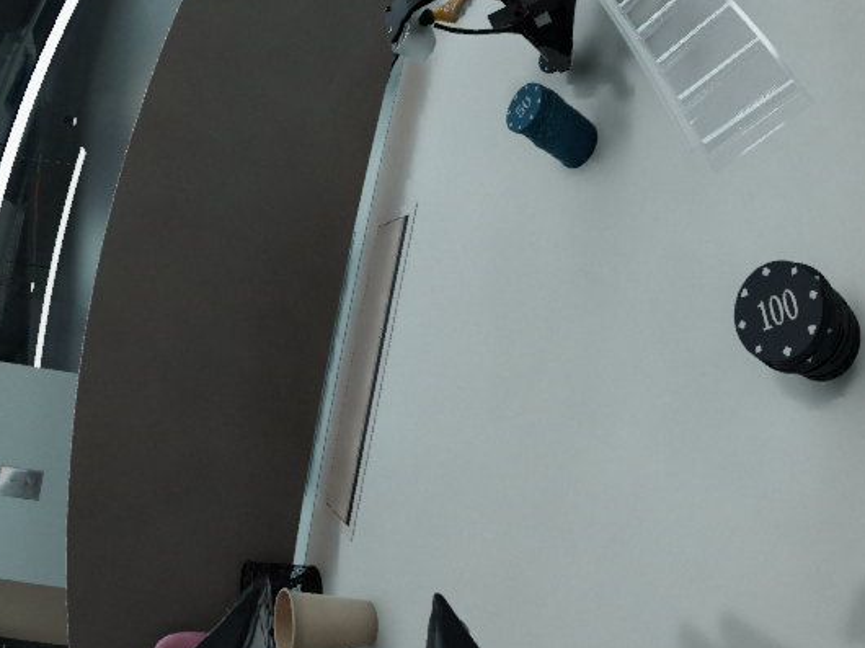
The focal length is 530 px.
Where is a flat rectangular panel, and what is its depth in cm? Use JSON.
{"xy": [340, 482], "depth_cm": 66.2}
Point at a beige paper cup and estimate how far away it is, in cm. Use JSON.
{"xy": [319, 622], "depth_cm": 48.2}
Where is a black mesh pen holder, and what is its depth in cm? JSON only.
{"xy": [315, 586], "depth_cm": 66.8}
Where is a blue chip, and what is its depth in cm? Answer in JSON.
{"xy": [524, 111], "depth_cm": 30.8}
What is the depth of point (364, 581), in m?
0.560
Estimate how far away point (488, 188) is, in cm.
44.4
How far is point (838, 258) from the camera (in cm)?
17.1
